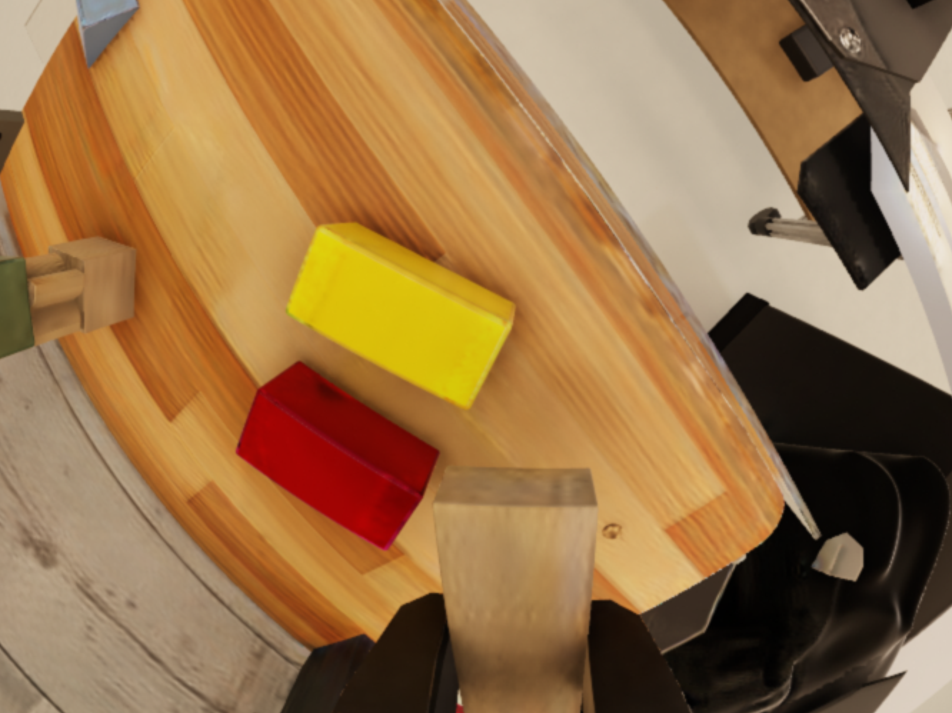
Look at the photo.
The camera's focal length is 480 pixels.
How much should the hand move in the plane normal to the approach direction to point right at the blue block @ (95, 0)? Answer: left by 18.7 centimetres, up by 19.5 centimetres
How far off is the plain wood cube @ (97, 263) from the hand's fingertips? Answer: 18.7 centimetres
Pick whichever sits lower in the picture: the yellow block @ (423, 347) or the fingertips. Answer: the fingertips
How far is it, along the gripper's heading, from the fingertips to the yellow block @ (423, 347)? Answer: 4.2 centimetres
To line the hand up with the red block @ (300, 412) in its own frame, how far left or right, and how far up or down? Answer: left by 6.8 centimetres, up by 3.3 centimetres
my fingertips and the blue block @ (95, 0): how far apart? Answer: 27.6 centimetres
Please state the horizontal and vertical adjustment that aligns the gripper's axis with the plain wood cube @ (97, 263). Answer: left by 16.2 centimetres, up by 8.0 centimetres
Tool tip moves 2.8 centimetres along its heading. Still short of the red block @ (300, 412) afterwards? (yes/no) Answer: yes
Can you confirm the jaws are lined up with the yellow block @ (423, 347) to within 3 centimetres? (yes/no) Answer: no
